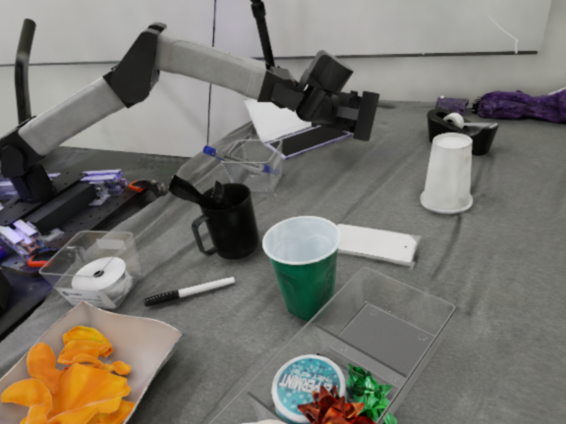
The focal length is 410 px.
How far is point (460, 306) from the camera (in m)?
0.541
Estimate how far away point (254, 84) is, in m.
0.708
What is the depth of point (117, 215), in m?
0.848
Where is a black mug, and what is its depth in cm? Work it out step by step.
Position in the image: (234, 243)
Edge pixels: (191, 229), (255, 216)
Apparent span = √((255 - 191)² + (229 - 216)²) = 65 px
Actual span ≈ 10.0 cm
Depth = focal length · actual span / apparent span = 410 · 10.0 / 65 = 63.1 cm
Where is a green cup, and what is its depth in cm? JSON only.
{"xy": [303, 276], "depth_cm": 48.2}
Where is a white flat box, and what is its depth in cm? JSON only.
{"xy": [359, 241], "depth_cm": 65.9}
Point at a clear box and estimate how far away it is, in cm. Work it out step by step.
Position in the image: (93, 292)
Edge pixels: (66, 299), (132, 234)
Apparent span = √((132 - 66)² + (299 - 234)²) = 93 px
Actual span ≈ 13.5 cm
Depth = focal length · actual span / apparent span = 410 · 13.5 / 93 = 59.5 cm
